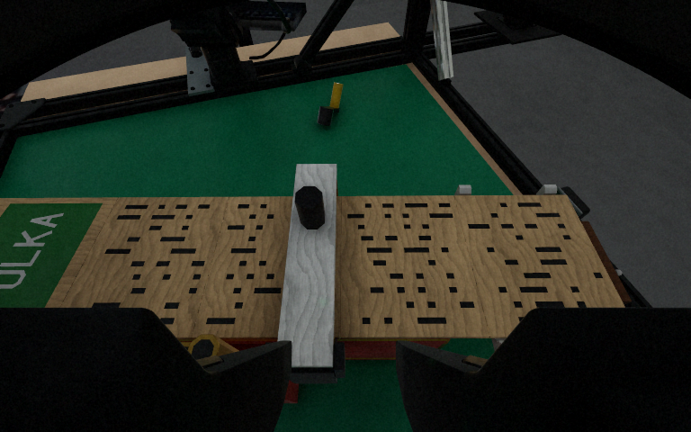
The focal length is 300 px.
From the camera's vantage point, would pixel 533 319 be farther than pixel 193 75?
No

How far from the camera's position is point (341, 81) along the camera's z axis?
588 millimetres

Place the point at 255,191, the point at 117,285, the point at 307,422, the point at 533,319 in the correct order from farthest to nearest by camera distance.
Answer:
the point at 255,191
the point at 307,422
the point at 117,285
the point at 533,319

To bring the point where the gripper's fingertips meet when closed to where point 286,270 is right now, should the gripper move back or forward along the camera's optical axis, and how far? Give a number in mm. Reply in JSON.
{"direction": "forward", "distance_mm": 78}

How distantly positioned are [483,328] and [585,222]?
0.423ft

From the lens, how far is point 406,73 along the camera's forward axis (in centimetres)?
60.2

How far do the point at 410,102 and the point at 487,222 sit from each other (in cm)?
38.3

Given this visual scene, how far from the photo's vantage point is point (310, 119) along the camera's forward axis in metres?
0.525

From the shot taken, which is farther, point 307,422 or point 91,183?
point 91,183

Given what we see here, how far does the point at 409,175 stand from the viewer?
45.0cm

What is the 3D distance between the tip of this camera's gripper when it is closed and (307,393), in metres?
0.229

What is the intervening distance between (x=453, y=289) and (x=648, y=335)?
0.171m

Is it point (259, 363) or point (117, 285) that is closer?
point (259, 363)

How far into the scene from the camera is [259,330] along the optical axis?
0.188 metres

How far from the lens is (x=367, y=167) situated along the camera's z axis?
0.460 meters

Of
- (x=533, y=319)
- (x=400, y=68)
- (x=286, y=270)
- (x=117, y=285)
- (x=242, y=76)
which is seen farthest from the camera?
(x=400, y=68)

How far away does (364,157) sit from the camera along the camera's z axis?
1.548 feet

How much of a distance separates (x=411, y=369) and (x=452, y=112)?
0.539 m

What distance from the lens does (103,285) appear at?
20.6 cm

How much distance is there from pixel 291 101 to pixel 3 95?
0.587m

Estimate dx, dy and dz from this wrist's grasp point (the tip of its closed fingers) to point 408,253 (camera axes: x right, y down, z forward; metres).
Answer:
(0.046, -0.023, 0.113)

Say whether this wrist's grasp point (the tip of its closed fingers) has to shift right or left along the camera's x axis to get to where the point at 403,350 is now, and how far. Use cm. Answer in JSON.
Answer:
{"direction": "right", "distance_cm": 1.8}

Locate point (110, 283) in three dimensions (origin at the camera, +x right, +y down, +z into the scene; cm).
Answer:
(-16.1, 4.6, 20.7)

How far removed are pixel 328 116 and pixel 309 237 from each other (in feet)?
1.142

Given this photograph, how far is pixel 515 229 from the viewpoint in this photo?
0.747ft

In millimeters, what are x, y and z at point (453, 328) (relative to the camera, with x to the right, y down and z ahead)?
(68, 70, 188)

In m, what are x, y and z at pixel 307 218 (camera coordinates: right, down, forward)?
(-0.023, 0.001, 0.184)
